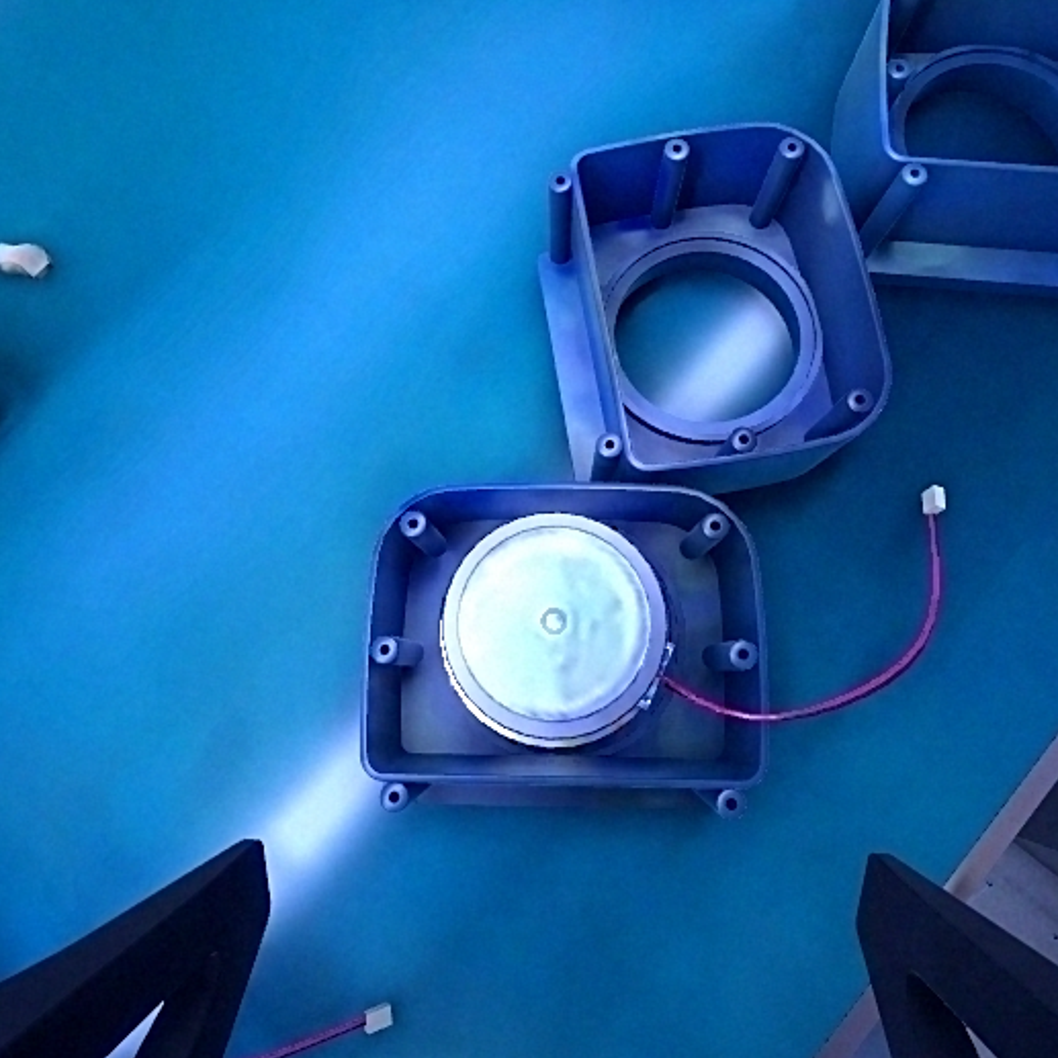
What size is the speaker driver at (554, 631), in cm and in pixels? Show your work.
Actual span ≈ 5.3 cm
Opposite edges: (483, 536), (625, 726)
Span in pixels = sqrt((625 - 483)^2 + (726 - 536)^2) = 237 px
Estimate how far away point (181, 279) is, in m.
0.199
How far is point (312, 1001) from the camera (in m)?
0.160
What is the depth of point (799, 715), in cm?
13.2
